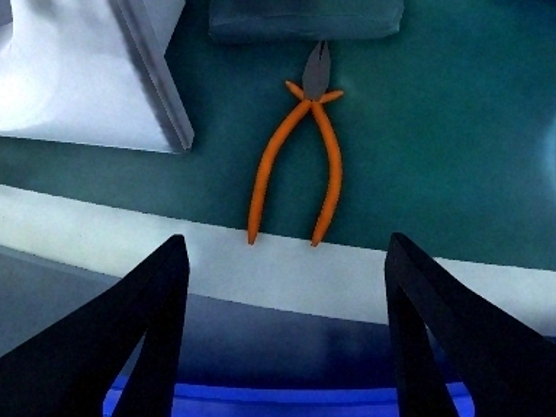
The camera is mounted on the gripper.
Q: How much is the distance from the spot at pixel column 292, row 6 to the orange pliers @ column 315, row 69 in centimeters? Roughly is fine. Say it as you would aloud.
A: three centimetres
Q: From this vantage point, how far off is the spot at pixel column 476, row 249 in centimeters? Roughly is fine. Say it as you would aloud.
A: twenty centimetres
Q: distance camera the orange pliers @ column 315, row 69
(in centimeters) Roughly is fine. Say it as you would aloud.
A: twenty-one centimetres
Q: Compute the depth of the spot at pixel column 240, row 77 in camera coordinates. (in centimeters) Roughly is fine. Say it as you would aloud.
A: twenty-two centimetres
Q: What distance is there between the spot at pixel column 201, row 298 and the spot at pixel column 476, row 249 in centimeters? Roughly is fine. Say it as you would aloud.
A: fourteen centimetres
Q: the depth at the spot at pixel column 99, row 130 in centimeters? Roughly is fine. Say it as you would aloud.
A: twenty centimetres
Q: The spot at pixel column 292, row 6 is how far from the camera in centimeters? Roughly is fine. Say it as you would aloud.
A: nineteen centimetres
